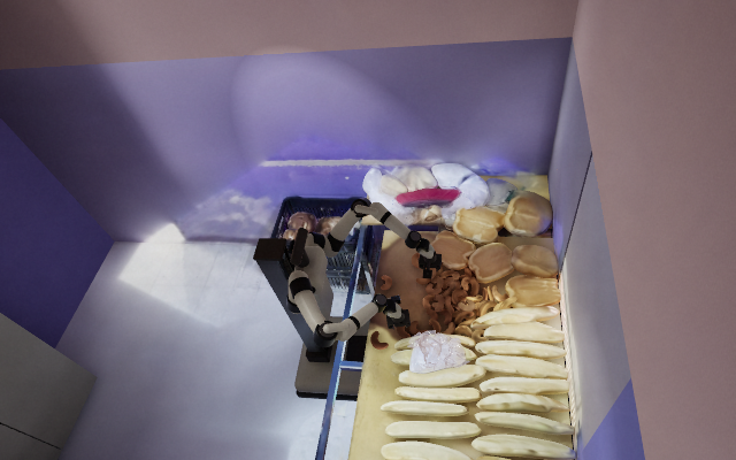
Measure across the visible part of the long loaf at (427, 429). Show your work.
Actual size ≈ 37.0 cm
Opposite edges: (386, 428), (480, 431)
Size in pixels = sqrt((480 - 386)^2 + (431 - 428)^2) = 94 px
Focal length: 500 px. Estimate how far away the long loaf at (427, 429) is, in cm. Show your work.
Depth = focal length * actual size / size in pixels = 500 * 37.0 / 94 = 196.8 cm
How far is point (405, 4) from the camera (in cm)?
210.6
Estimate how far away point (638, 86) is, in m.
1.217
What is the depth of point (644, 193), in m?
1.158
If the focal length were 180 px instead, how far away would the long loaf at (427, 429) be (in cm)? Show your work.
Depth = focal length * actual size / size in pixels = 180 * 37.0 / 94 = 70.9 cm
